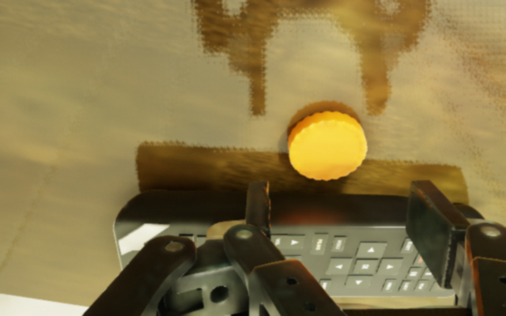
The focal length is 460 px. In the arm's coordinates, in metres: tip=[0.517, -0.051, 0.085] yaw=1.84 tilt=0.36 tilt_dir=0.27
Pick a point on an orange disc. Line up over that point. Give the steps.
Orange disc: at (339, 146)
Going straight down, the gripper lands at: (328, 160)
Error right in the image ≈ 0.003 m
Error up in the image ≈ 0.007 m
Image right, in the arm's axes = (cos(yaw), sin(yaw)) = (cos(1.84), sin(1.84)) = (-0.266, 0.964)
Image up, in the arm's axes = (-sin(yaw), cos(yaw)) = (-0.964, -0.266)
Move = error right × image right + error up × image up = 0.003 × (-0.266, 0.964) + 0.007 × (-0.964, -0.266) = (-0.008, 0.001) m
Goal = tip + move = (0.517, -0.051) + (-0.008, 0.001) = (0.509, -0.050) m
Distance to move = √((-0.008)² + 0.001²) = 0.008 m
Lined up before the move (within 0.02 m)? 0.008 < 0.02, so yes
